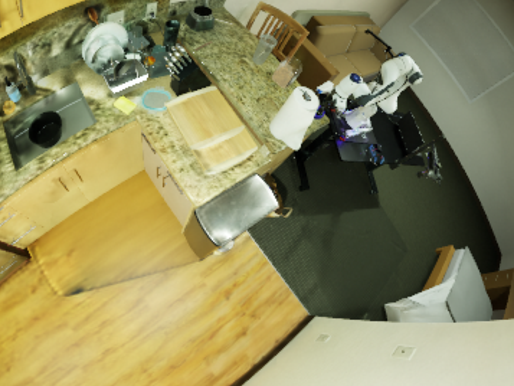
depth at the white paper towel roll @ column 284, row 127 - 1.23 meters
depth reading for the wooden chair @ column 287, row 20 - 1.68 meters
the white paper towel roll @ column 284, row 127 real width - 0.16 meters
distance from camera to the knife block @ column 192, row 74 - 1.17 meters
